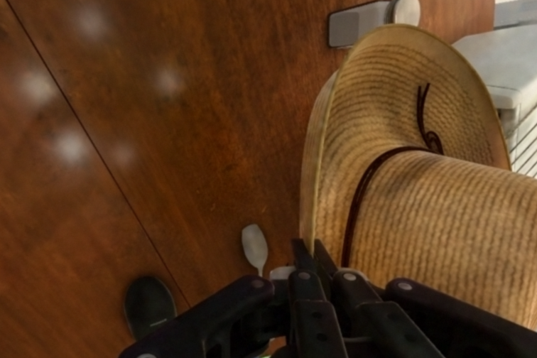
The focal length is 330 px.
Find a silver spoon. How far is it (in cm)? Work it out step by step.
Pixel: (258, 242)
Opposite edges: (249, 225), (262, 270)
Apparent span = sqrt((262 - 249)^2 + (270 - 225)^2) = 47 px
Physical span: about 7.3 cm
Distance = focal length * physical span / apparent span = 330 * 7.3 / 47 = 51.3 cm
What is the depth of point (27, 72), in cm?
29.4
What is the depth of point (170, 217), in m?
0.408
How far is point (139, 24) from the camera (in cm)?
32.8
